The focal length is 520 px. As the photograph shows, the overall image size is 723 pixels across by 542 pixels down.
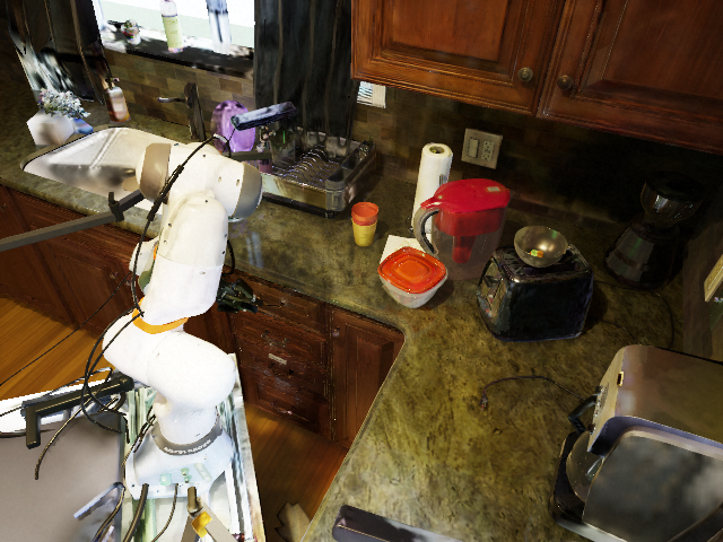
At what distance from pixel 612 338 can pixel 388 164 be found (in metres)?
0.928

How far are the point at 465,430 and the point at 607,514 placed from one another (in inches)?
12.23

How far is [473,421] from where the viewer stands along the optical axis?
1.148m

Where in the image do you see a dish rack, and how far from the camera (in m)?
[307, 195], 1.626 m

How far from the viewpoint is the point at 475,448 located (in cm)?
110.0

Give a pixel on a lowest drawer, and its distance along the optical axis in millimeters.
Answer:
[270,390], 1948 millimeters

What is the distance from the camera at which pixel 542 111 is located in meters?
1.111

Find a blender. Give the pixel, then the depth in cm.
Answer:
(661,186), 133.2 cm

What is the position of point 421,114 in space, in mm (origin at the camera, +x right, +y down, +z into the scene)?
(194, -501, 1673)

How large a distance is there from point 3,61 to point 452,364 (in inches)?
96.16

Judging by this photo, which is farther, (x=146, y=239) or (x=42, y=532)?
(x=146, y=239)

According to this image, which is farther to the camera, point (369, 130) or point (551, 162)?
point (369, 130)

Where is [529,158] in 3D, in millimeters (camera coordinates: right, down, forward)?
(519, -347, 1615)

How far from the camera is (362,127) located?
1794mm

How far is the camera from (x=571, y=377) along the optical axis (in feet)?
4.073

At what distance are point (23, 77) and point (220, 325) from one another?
63.25 inches

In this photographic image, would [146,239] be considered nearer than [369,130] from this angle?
Yes

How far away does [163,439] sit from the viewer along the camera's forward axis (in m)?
1.032

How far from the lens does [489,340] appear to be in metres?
1.322

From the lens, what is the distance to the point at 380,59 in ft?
3.959
